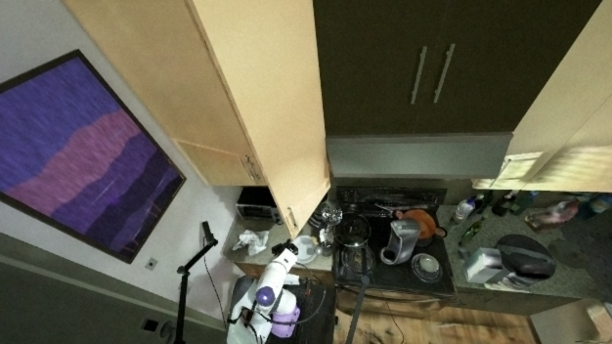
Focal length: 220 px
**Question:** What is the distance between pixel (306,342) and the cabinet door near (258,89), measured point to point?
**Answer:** I'd say 1.51 meters.

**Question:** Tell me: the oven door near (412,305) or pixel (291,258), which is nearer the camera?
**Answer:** The nearer one is pixel (291,258).

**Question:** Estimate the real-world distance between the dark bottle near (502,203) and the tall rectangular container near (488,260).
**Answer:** Best guess: 0.59 meters.

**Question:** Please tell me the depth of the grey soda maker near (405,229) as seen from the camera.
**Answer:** About 1.23 meters from the camera.

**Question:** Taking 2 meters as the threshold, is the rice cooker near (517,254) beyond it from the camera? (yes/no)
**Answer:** no

